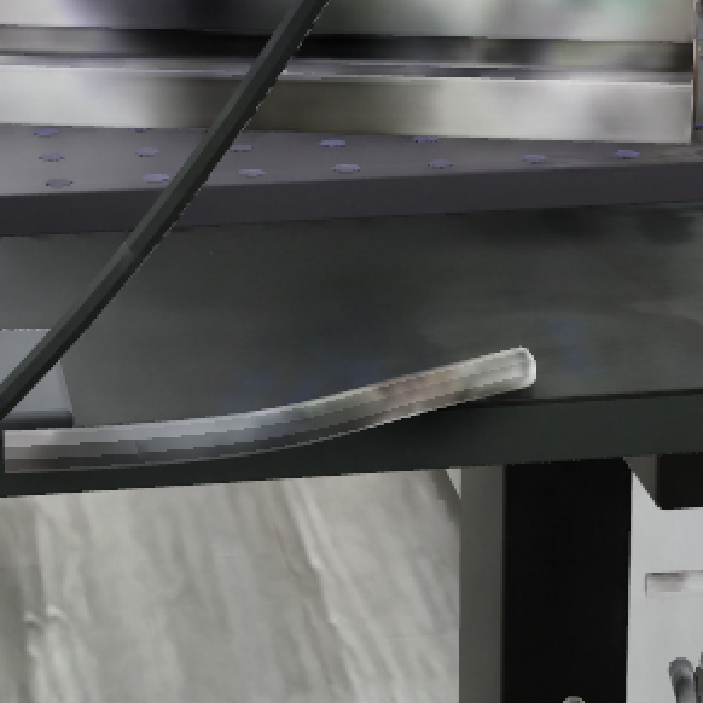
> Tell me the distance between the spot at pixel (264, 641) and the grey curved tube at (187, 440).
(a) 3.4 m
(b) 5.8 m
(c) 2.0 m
(c)
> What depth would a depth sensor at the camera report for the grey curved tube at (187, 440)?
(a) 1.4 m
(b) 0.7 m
(b)
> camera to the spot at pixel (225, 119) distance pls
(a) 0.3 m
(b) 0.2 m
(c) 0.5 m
(c)
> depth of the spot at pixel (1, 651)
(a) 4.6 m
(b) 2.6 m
(b)
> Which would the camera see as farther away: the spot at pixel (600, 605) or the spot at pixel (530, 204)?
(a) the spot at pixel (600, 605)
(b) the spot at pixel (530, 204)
(a)
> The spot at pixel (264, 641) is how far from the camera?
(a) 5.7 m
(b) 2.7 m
(b)
